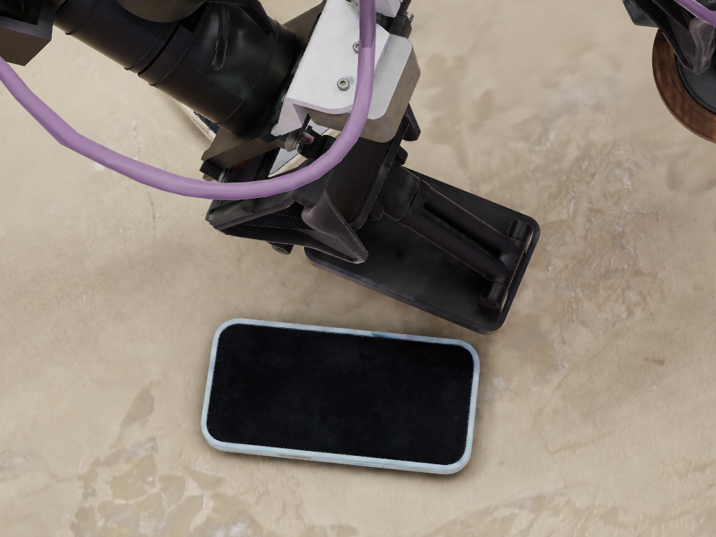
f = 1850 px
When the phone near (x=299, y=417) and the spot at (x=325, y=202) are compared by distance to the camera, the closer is the spot at (x=325, y=202).
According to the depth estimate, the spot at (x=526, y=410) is 103.9 centimetres from the camera.
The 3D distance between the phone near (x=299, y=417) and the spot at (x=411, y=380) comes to 6.6 centimetres.
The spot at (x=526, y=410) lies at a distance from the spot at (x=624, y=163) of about 16.0 centimetres.
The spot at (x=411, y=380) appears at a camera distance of 103.3 centimetres.
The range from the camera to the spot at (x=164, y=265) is 107.4 centimetres.
